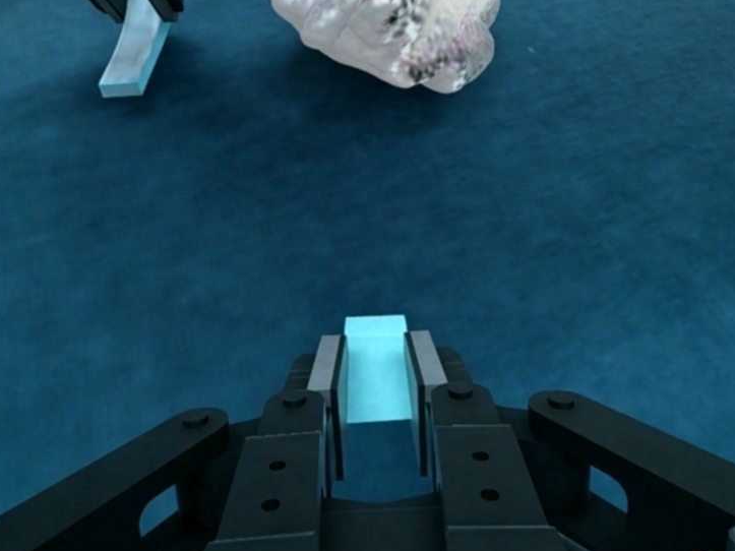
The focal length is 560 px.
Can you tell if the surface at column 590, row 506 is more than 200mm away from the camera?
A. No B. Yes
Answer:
A. No
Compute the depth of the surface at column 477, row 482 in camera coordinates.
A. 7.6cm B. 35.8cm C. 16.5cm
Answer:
A. 7.6cm
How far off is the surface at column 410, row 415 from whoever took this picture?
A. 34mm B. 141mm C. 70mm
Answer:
B. 141mm
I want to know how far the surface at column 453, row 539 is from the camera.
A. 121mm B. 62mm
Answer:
B. 62mm
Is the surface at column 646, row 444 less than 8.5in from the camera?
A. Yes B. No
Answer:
A. Yes
